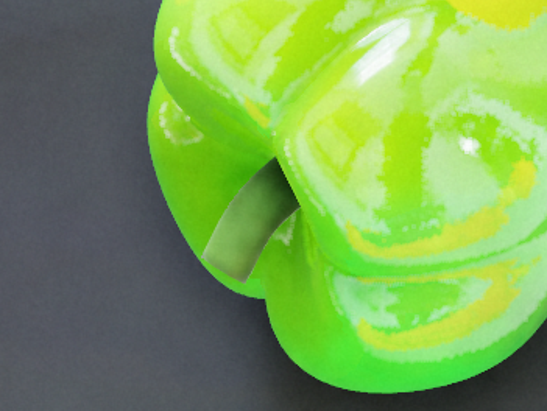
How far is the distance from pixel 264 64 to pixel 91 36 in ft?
0.278

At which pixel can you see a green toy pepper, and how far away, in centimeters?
[524,77], 41.0 centimeters

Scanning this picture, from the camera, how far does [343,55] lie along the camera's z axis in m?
0.407

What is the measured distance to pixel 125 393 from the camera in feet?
1.524

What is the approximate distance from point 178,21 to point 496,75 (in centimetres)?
4.3

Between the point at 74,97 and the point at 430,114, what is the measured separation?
3.79 inches

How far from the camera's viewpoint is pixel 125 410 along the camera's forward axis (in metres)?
0.463

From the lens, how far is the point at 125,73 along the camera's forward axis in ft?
1.587

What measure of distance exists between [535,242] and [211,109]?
47 millimetres

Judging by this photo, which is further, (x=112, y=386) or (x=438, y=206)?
(x=112, y=386)

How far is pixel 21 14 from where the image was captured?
19.20 inches

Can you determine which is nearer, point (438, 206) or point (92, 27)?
point (438, 206)

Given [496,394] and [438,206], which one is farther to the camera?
[496,394]

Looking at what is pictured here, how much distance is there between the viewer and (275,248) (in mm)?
432

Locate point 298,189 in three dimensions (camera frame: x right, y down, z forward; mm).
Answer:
(3, -2, 405)

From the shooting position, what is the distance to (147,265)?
1.548ft

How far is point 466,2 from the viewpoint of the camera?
413 millimetres

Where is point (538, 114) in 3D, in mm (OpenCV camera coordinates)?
(35, -12, 410)
